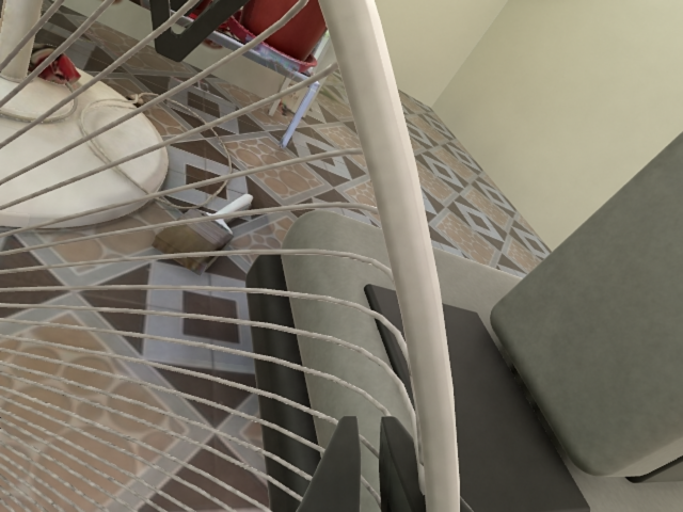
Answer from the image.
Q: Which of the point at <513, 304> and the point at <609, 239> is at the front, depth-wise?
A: The point at <609, 239>.
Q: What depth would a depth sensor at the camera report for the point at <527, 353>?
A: About 0.385 metres.
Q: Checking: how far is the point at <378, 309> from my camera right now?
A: About 0.374 metres.
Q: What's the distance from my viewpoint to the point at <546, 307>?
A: About 0.380 metres.
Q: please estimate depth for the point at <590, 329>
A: About 0.345 metres.
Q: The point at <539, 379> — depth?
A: About 0.370 metres.
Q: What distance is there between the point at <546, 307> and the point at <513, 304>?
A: About 0.033 metres.
